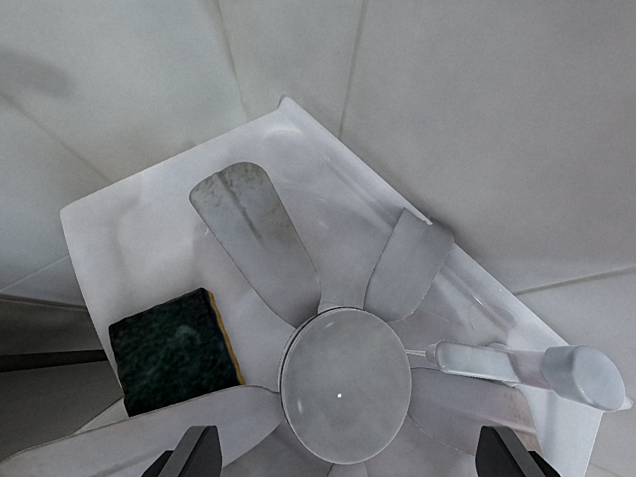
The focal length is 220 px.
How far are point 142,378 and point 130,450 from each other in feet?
0.155

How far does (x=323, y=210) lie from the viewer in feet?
0.968

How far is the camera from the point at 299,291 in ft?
0.575

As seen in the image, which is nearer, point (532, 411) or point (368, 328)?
point (368, 328)

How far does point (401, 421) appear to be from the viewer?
0.140 meters

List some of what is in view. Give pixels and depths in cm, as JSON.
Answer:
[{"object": "ceiling fan", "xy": [357, 354], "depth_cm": 14.1}, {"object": "white tap knob", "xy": [576, 370], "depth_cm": 13.6}]

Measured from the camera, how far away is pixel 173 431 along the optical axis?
13.8 cm

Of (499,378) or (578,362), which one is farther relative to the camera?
(499,378)

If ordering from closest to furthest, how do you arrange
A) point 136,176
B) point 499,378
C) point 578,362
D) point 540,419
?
point 578,362 → point 499,378 → point 540,419 → point 136,176

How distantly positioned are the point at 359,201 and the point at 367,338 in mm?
178

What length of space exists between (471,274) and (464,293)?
24 millimetres

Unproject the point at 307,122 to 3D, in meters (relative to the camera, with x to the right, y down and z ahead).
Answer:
(-0.011, -0.154, 0.300)

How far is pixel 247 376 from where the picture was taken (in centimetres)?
21.0

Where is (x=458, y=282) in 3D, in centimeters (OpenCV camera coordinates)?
(16.4, 5.1, 24.1)

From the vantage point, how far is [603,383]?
132 millimetres

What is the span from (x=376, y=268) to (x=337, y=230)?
0.346 feet

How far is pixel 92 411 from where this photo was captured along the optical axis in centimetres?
77.1

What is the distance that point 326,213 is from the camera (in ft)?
0.968
